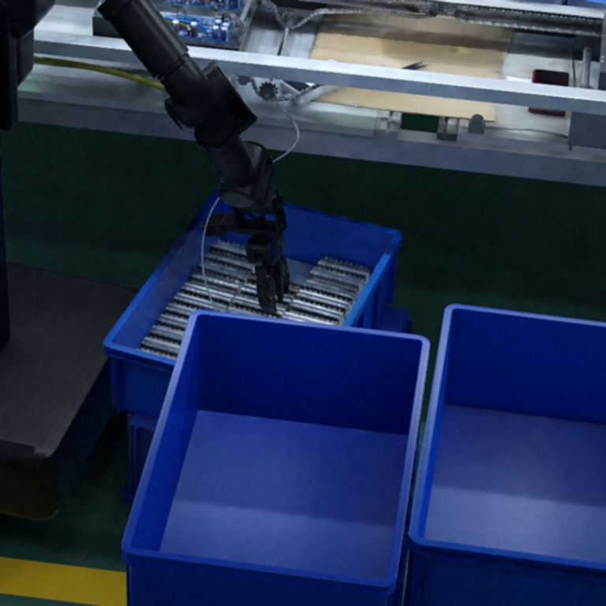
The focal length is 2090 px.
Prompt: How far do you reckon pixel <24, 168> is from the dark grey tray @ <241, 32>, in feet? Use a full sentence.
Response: distance from pixel <24, 168> to the dark grey tray @ <241, 32> is roughly 3.6 feet

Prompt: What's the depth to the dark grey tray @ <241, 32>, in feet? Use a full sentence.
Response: The distance from the camera to the dark grey tray @ <241, 32> is 14.1 feet.

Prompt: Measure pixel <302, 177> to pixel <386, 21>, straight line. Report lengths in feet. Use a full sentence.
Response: A straight line from pixel <302, 177> to pixel <386, 21> would be 2.4 feet long.

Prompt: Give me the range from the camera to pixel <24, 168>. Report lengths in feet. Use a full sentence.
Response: The picture puts pixel <24, 168> at a depth of 17.1 feet.

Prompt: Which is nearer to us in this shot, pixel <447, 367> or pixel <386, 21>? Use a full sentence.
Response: Comparing pixel <447, 367> and pixel <386, 21>, the smaller distance from the camera belongs to pixel <447, 367>.

